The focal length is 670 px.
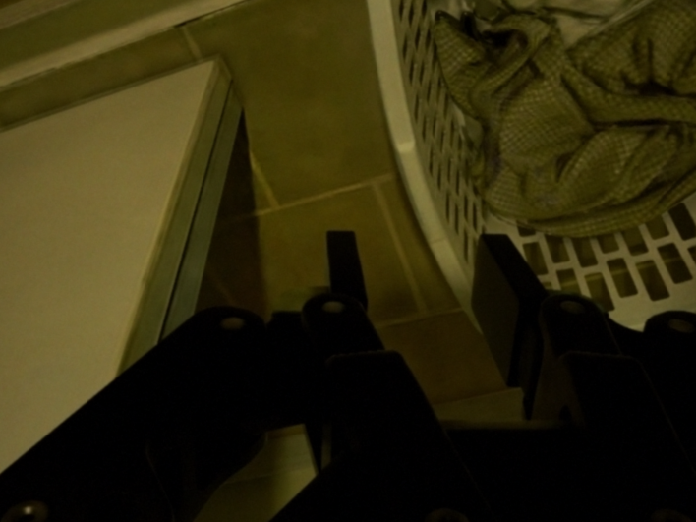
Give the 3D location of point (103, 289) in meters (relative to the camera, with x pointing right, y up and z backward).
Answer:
(-0.197, -0.023, -0.538)

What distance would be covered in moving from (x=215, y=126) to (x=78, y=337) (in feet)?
1.117

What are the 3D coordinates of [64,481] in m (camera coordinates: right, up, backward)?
(-0.034, -0.027, -0.081)

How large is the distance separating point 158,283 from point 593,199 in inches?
22.33

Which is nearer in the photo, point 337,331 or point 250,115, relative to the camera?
point 337,331

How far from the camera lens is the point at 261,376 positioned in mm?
117

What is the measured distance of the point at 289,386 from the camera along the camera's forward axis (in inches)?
4.86

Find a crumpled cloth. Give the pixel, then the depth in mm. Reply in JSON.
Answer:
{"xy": [567, 130], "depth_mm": 841}

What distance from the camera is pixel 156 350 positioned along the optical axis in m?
0.107

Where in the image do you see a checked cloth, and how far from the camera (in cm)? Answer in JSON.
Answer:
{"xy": [692, 65], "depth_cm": 73.1}

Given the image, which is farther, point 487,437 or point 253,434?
point 253,434

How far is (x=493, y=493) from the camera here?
0.085 meters

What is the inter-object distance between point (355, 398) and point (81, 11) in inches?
44.15

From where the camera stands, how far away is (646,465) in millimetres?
82

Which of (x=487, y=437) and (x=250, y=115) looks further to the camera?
(x=250, y=115)

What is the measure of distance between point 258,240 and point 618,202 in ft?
1.733

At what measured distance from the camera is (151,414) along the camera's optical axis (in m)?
0.093

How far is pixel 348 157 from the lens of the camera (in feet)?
3.127

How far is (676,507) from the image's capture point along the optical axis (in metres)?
0.076
